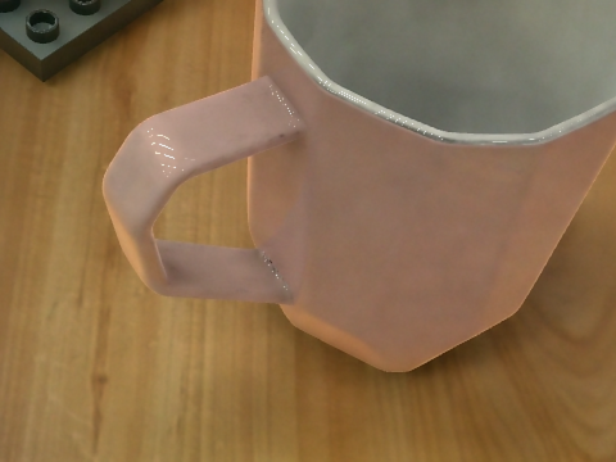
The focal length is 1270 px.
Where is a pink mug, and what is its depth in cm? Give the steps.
Position in the image: (361, 172)
Edges: (102, 186), (591, 186)
Size in pixels = 591 - 102 = 489 px
Physical size ≈ 9.8 cm
Distance from the camera = focal length · physical size / size in pixels = 1270 · 9.8 / 489 = 25.5 cm
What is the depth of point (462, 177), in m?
0.240
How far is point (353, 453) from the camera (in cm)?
31.7
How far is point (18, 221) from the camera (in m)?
0.338
